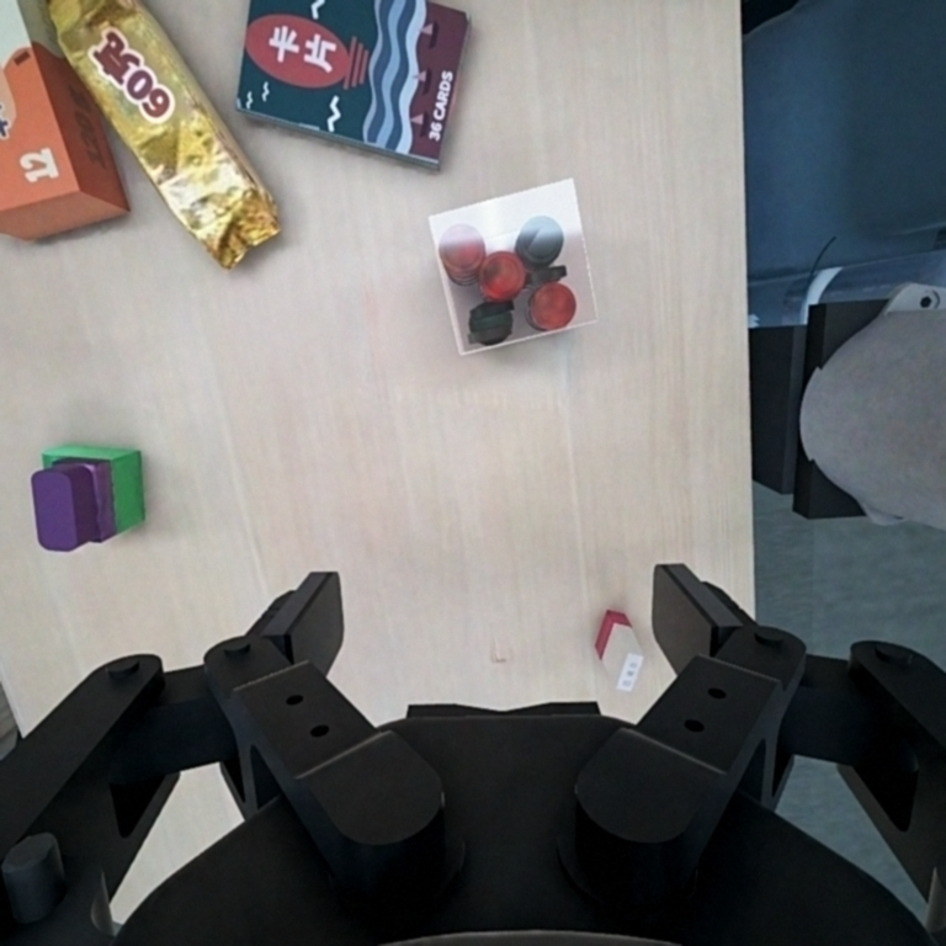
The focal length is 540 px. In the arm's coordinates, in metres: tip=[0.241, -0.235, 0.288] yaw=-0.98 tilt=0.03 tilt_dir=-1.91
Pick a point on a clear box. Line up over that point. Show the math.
Clear box: pixel (509, 296)
Spot straight below the gripper: (482, 429)
Error right in the image ≈ 0.017 m
Error up in the image ≈ 0.096 m
Image right, in the arm's axes = (cos(yaw), sin(yaw)) = (cos(-0.98), sin(-0.98)) = (0.557, -0.830)
Image up, in the arm's axes = (-sin(yaw), cos(yaw)) = (0.830, 0.557)
Move = error right × image right + error up × image up = 0.017 × (0.557, -0.830) + 0.096 × (0.830, 0.557) = (0.089, 0.039) m
Target = tip + move = (0.241, -0.235) + (0.089, 0.039) = (0.330, -0.196) m
Length of the move = √(0.089² + 0.039²) = 0.097 m
Already lined up (within 0.02 m)? 0.097 ≥ 0.02, so no
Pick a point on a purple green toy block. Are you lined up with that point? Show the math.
Purple green toy block: pixel (88, 492)
Spot straight below the gripper: (482, 429)
Error right in the image ≈ -0.290 m
Error up in the image ≈ -0.026 m
Image right, in the arm's axes = (cos(yaw), sin(yaw)) = (cos(-0.98), sin(-0.98)) = (0.557, -0.830)
Image up, in the arm's axes = (-sin(yaw), cos(yaw)) = (0.830, 0.557)
Move = error right × image right + error up × image up = -0.290 × (0.557, -0.830) + (-0.026) × (0.830, 0.557) = (-0.183, 0.226) m
Target = tip + move = (0.241, -0.235) + (-0.183, 0.226) = (0.058, -0.009) m
Length of the move = √((-0.183)² + 0.226²) = 0.291 m
Lined up (within 0.02 m)? 0.291 ≥ 0.02, so no
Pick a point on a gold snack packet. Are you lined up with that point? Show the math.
Gold snack packet: pixel (115, 72)
Spot straight below the gripper: (482, 429)
Error right in the image ≈ -0.229 m
Error up in the image ≈ 0.247 m
Image right, in the arm's axes = (cos(yaw), sin(yaw)) = (cos(-0.98), sin(-0.98)) = (0.557, -0.830)
Image up, in the arm's axes = (-sin(yaw), cos(yaw)) = (0.830, 0.557)
Move = error right × image right + error up × image up = -0.229 × (0.557, -0.830) + 0.247 × (0.830, 0.557) = (0.077, 0.328) m
Target = tip + move = (0.241, -0.235) + (0.077, 0.328) = (0.318, 0.093) m
Length of the move = √(0.077² + 0.328²) = 0.337 m
Lined up (within 0.02 m)? 0.337 ≥ 0.02, so no
